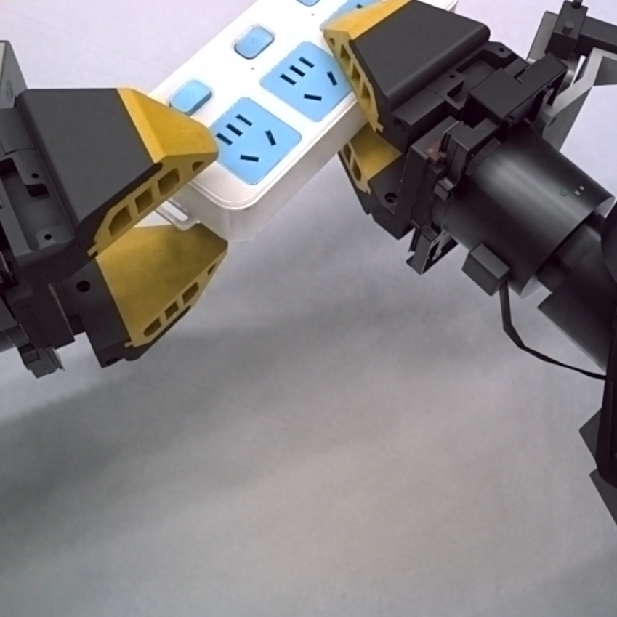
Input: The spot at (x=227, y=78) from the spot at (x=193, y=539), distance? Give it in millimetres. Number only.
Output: 230
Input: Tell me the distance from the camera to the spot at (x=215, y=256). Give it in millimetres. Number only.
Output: 392
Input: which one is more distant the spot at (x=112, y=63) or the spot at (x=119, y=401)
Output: spot at (x=112, y=63)
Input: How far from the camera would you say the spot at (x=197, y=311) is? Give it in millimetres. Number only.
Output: 490
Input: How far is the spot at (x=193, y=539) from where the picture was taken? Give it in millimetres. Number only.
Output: 446
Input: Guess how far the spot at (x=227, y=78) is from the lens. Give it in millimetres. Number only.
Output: 375
